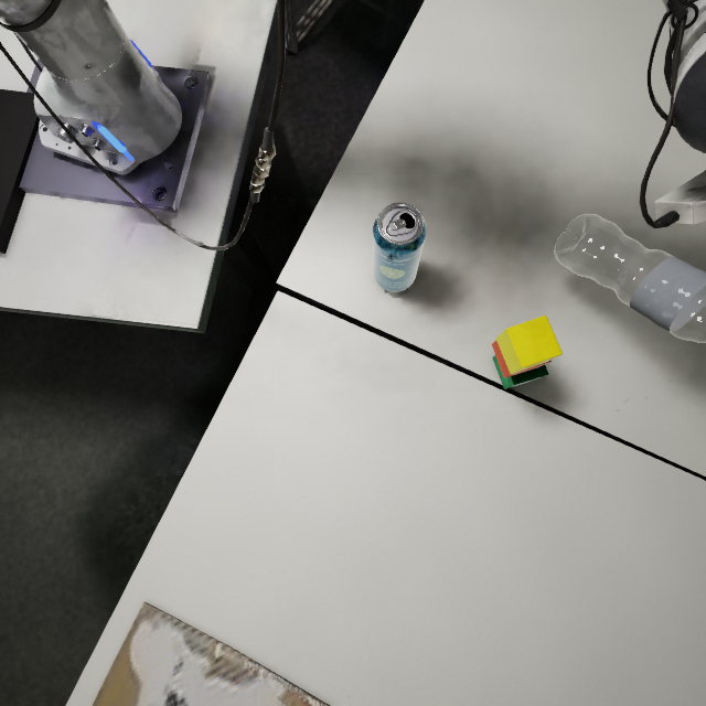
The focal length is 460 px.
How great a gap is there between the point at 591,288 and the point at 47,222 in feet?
2.81

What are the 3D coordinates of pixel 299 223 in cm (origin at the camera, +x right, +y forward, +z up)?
(-17.8, 152.7, 43.2)

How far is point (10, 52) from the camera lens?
2.634ft

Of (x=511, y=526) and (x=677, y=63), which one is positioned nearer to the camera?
(x=677, y=63)

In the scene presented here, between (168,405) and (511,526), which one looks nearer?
(511,526)

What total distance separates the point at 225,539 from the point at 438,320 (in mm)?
440

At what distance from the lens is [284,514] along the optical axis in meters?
0.65

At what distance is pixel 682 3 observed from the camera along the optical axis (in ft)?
1.10

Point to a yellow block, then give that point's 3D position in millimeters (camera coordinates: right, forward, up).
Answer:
(538, 342), at (213, 525, 12)

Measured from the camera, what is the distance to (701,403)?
648mm

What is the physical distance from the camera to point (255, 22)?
0.79 m

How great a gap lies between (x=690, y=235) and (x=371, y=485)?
2.005ft

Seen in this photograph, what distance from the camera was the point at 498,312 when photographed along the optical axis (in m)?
0.69

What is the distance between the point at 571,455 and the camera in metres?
0.64

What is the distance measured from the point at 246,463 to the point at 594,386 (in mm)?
514

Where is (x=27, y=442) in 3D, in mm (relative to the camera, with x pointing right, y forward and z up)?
(-1018, 1429, -281)

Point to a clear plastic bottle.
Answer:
(666,306)

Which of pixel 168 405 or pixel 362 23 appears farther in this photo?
pixel 362 23

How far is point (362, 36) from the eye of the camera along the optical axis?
1654 millimetres

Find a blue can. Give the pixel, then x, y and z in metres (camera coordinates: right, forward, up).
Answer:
(391, 236), at (0.045, 0.544, 0.138)
